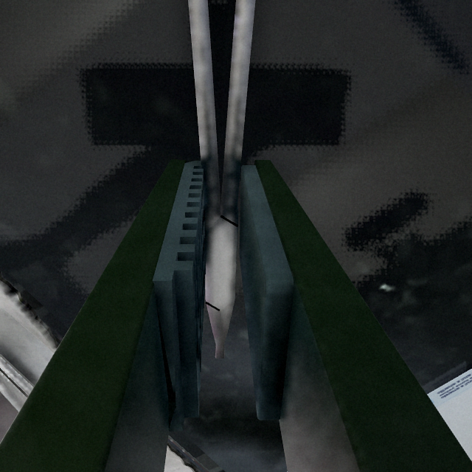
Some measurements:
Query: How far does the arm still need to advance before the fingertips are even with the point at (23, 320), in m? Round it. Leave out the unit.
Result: 0.03
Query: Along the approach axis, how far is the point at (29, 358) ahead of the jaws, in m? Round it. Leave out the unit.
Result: 0.05
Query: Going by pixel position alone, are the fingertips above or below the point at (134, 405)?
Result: above
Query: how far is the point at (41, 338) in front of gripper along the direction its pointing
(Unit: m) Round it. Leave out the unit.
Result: 0.03
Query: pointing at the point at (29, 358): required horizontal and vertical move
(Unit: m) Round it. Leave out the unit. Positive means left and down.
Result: (+0.09, +0.09)
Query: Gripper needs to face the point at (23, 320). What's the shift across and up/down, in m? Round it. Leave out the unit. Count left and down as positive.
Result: (+0.07, +0.05)
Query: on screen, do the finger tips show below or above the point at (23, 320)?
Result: above
